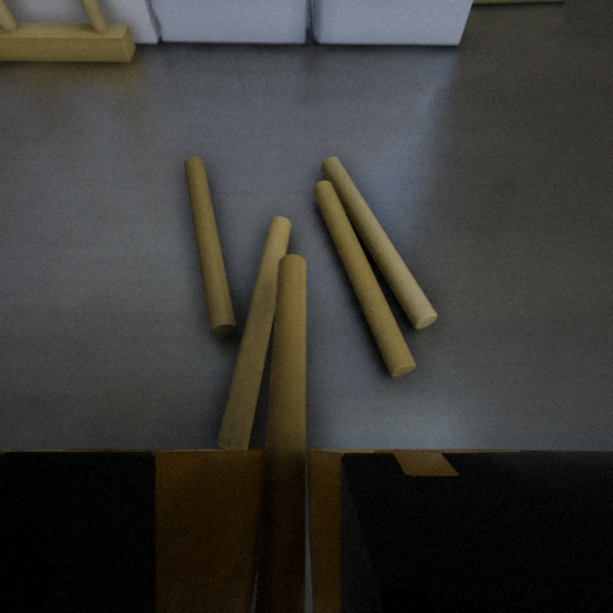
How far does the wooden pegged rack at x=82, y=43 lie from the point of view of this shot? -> It's about 223 millimetres away.
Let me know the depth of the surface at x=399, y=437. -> That's 119 millimetres.
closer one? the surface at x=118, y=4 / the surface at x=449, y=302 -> It's the surface at x=449, y=302.
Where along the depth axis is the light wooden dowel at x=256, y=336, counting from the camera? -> Estimated at 126 millimetres.
